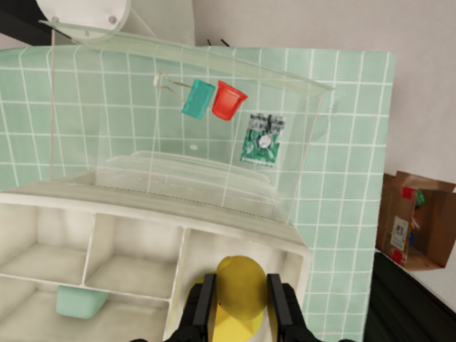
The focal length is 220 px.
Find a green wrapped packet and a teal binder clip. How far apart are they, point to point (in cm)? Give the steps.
Green wrapped packet: at (266, 143), depth: about 21.4 cm
Teal binder clip: at (192, 109), depth: about 20.6 cm
Offset in the image plane: about 7.7 cm
Depth offset = 21.4 - 20.6 = 0.8 cm
Straight-line distance = sqrt(offset in the image plane^2 + depth offset^2) = sqrt(7.7^2 + 0.8^2) = 7.7 cm
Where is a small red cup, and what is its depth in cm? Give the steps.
Location: (226, 100)
Opposite edges: (217, 117), (233, 87)
Size in the image = sqrt((233 - 217)^2 + (117 - 87)^2) = 34 px
True size: about 2.9 cm
Distance from the camera = focal length * true size / size in the image = 220 * 2.9 / 34 = 18.8 cm
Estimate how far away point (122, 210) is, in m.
0.14
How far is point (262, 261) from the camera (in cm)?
18.4
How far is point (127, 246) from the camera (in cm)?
17.8
